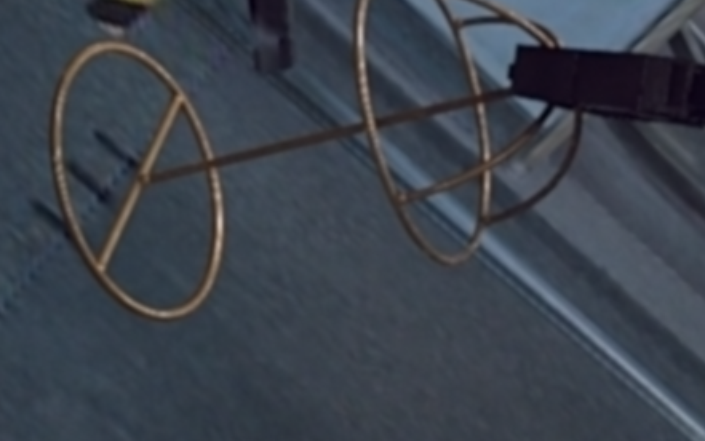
From where the picture was taken, the gold wire stand near (453, 24) is about 91.0 centimetres away.
Out of the spot at pixel (561, 61) and the spot at pixel (275, 149), the one further from the camera is the spot at pixel (275, 149).
The z-distance from the camera to the spot at pixel (363, 111) is 78.3 centimetres.
From the viewpoint, the spot at pixel (486, 187) is farther than the spot at pixel (597, 67) by approximately 14.4 centimetres.
The gold wire stand near (453, 24) lies at a distance from the spot at pixel (597, 67) of about 15.9 centimetres.
The spot at pixel (499, 93) sits 83.6 centimetres from the camera.
From the viewpoint of this photo, the spot at pixel (167, 174) is 91.8 centimetres away.
The distance from the spot at pixel (167, 174) to the spot at pixel (561, 61) is 25.0 centimetres.
